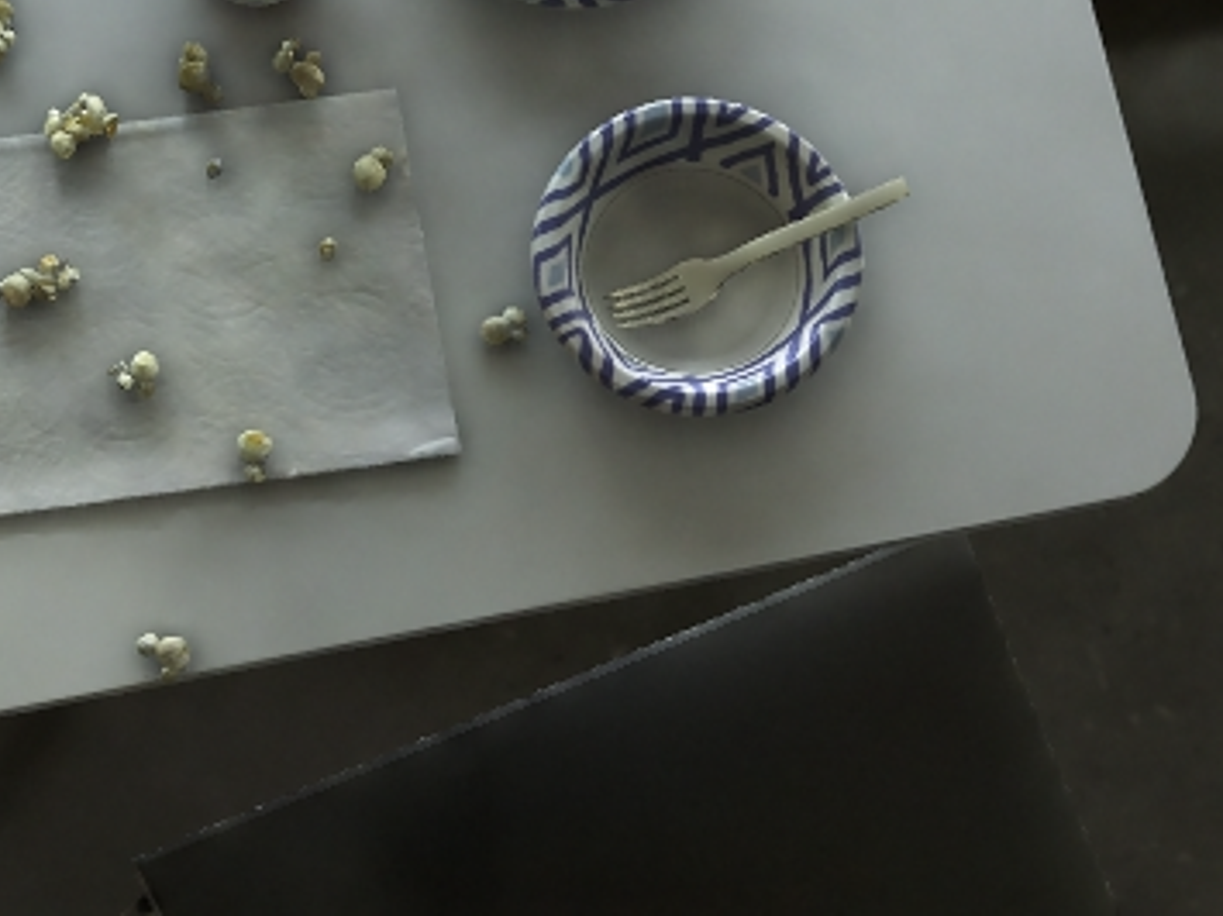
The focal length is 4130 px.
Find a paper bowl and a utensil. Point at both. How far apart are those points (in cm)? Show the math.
Paper bowl: pixel (611, 242), depth ≈ 193.1 cm
Utensil: pixel (694, 270), depth ≈ 191.5 cm
Difference across the image ≈ 3.9 cm
Depth difference = 193.1 - 191.5 = 1.6 cm
Distance = √(difference across the image² + depth difference²) = √(3.9² + 1.6²) = 4.2 cm
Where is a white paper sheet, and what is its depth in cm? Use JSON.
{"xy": [132, 235], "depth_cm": 192.7}
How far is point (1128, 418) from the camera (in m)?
1.912
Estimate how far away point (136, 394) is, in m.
1.906
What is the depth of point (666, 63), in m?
1.957
